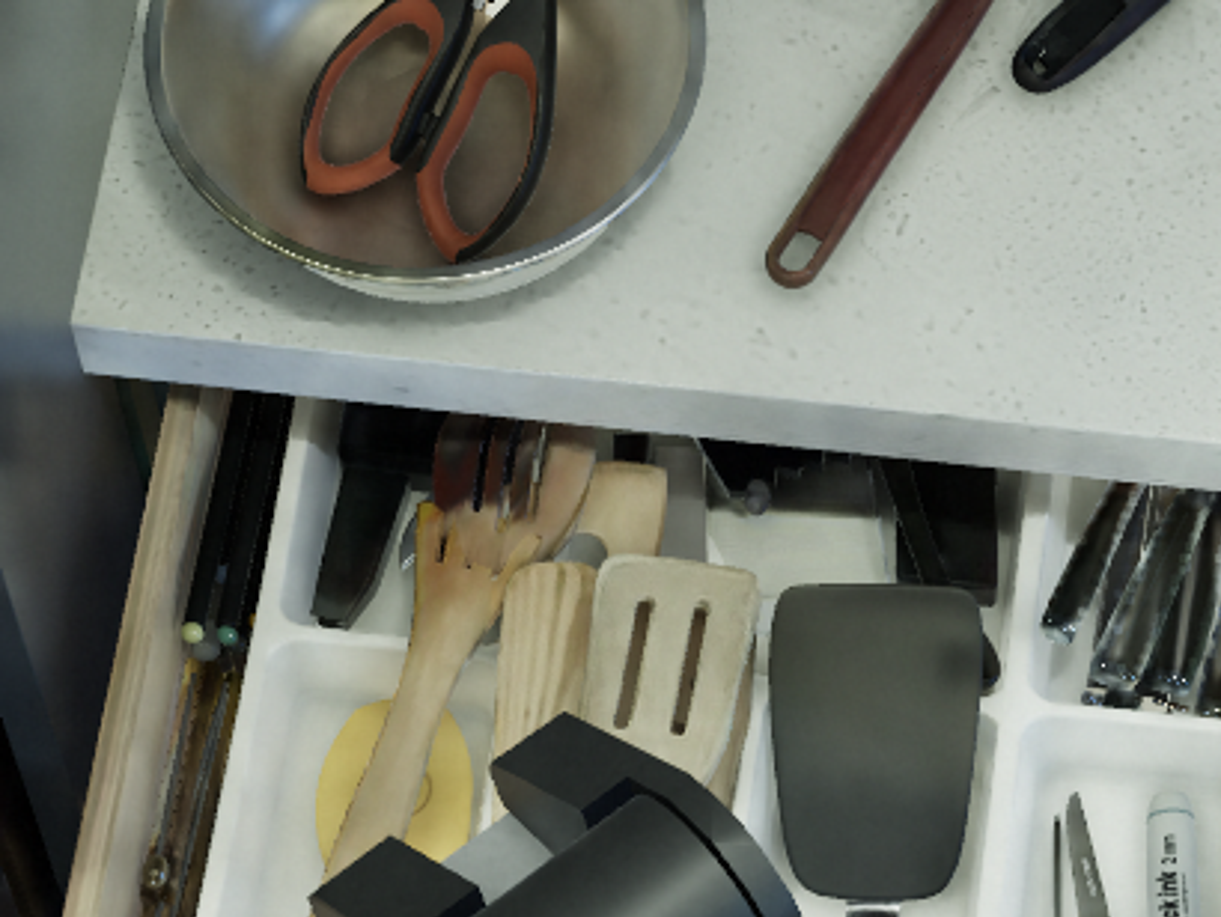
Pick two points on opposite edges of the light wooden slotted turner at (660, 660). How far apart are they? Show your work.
Physical size ≈ 5.7 cm
Opposite edges: (590, 643), (741, 681)
Size in the image = √((741 − 590)² + (681 − 643)²) = 156 px
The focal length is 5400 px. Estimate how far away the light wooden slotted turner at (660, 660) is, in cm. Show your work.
Distance = focal length × physical size / size in the image = 5400 × 5.7 / 156 = 197.3 cm
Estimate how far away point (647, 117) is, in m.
1.95
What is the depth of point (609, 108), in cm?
196.7
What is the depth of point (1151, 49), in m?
1.99
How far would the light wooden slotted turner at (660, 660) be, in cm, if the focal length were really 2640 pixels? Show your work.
Distance = focal length × physical size / size in the image = 2640 × 5.7 / 156 = 96.5 cm
